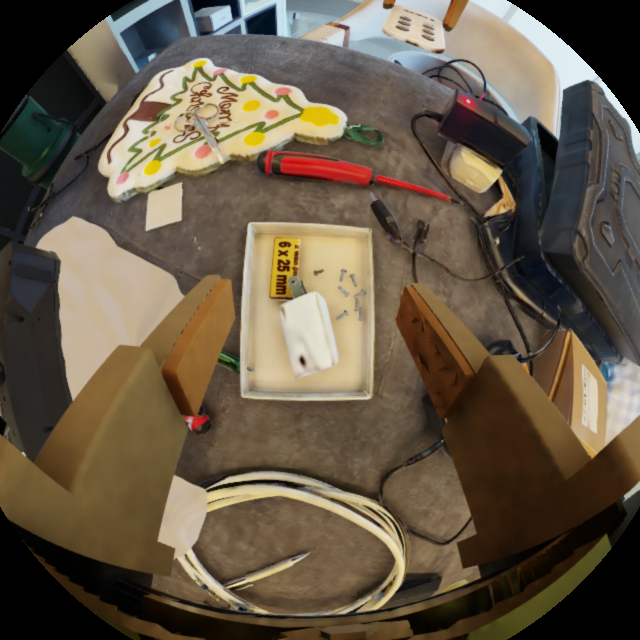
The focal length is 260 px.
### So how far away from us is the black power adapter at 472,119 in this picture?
120 millimeters.

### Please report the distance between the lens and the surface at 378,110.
185 millimeters.

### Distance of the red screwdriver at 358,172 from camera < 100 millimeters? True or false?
False.

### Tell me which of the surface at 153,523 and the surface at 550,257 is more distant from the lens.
The surface at 550,257.

